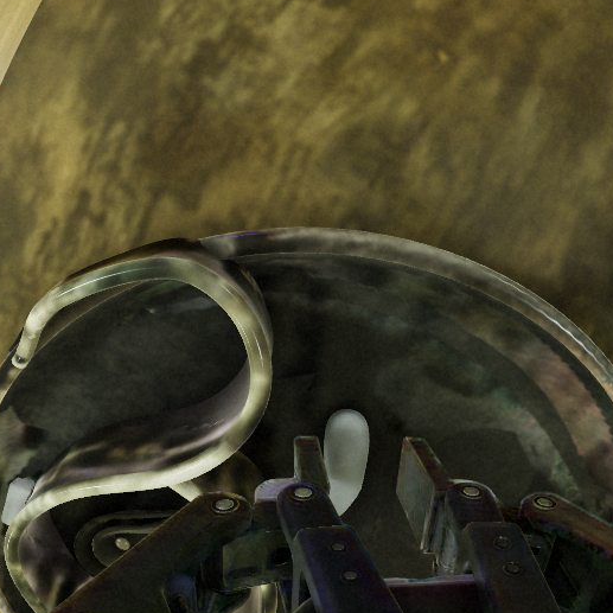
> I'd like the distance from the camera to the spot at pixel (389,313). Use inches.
~6.2 in.
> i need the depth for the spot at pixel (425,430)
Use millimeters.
~178 mm.
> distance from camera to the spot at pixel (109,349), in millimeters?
~160 mm.
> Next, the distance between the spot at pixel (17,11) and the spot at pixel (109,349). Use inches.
~38.7 in.
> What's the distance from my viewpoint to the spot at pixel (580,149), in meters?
~0.164 m.
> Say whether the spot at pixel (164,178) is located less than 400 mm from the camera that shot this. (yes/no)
Yes.
